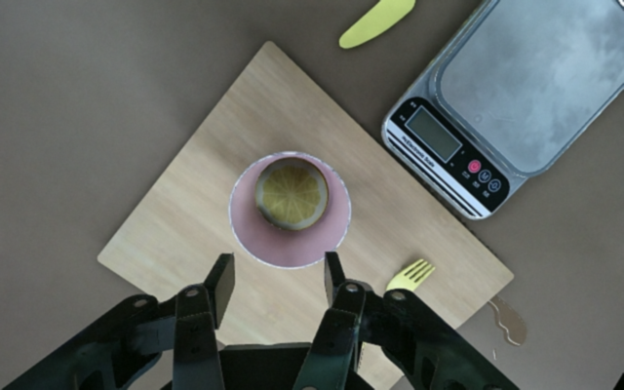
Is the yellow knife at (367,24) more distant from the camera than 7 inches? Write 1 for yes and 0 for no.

1

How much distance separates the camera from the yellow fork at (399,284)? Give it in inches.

10.9 inches

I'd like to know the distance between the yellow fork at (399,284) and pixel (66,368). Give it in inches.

10.1 inches

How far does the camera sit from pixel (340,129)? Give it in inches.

9.5 inches

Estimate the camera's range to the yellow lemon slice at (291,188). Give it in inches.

8.3 inches

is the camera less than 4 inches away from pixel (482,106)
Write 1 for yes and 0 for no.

0

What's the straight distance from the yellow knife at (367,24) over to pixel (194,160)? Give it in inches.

7.5 inches

